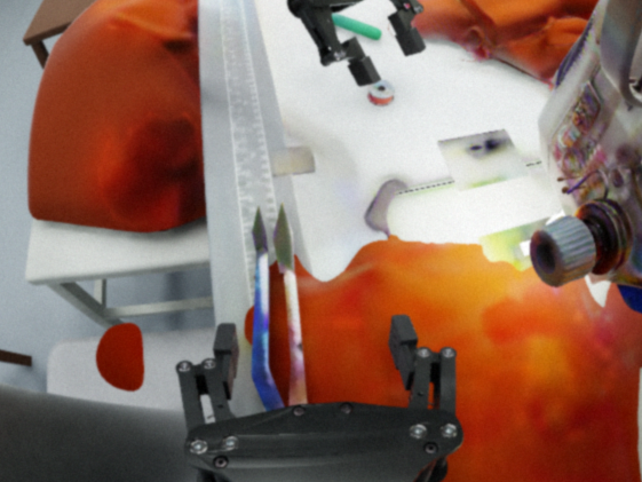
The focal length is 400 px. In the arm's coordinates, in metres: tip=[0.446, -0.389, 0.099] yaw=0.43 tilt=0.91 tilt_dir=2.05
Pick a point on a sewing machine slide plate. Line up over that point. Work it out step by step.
Sewing machine slide plate: at (467, 162)
Spot straight below the gripper: (316, 348)
Error right in the picture ≈ 0.117 m
Error up in the picture ≈ 0.119 m
Picture right, in the arm's axes = (cos(yaw), sin(yaw)) = (cos(0.43), sin(0.43)) = (0.909, 0.417)
Picture up, in the arm's axes = (-sin(yaw), cos(yaw)) = (-0.417, 0.909)
Move = error right × picture right + error up × picture up = 0.117 × (0.909, 0.417) + 0.119 × (-0.417, 0.909) = (0.057, 0.157) m
Goal = tip + move = (0.446, -0.389) + (0.057, 0.157) = (0.503, -0.232) m
Distance to move = √(0.057² + 0.157²) = 0.167 m
Lined up before moving (within 0.02 m)? 0.167 ≥ 0.02, so no
